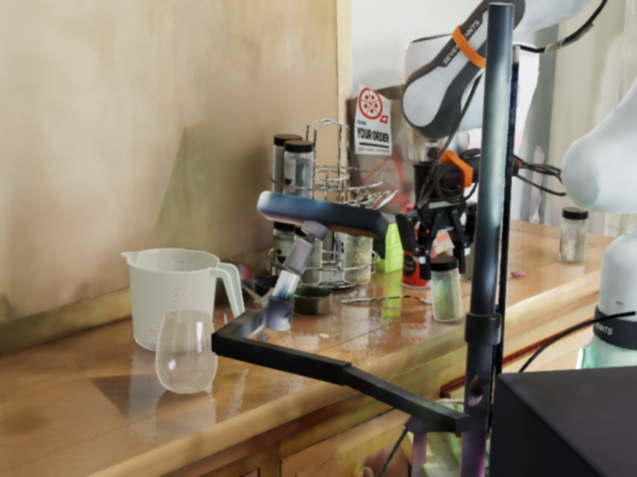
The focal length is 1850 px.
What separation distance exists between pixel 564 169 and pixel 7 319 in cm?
77.3

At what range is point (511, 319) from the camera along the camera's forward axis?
2.84 metres

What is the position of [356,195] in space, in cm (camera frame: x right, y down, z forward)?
(6.4, -7.4, 313.8)

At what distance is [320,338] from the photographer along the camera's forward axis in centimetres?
264.0

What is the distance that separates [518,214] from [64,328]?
157.7cm

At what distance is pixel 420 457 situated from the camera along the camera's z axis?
244.9 cm

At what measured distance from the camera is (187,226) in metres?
2.80

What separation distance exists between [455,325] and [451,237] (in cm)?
13.0

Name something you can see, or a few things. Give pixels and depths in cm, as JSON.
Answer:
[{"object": "clear glass", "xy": [183, 362], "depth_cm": 234.3}, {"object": "silver wire rack", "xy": [316, 187], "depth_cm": 296.1}]

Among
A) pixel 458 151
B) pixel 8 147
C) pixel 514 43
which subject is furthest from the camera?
pixel 514 43

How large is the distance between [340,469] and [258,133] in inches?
23.77

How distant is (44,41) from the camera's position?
250.9 cm

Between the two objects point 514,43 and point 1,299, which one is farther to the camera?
point 514,43

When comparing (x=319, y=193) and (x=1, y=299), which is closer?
(x=1, y=299)

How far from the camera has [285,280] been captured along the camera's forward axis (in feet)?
7.74

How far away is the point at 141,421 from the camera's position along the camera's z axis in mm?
2268

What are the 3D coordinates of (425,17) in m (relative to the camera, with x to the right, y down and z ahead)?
(0.204, -0.419, 3.517)

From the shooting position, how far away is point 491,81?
219.0 cm
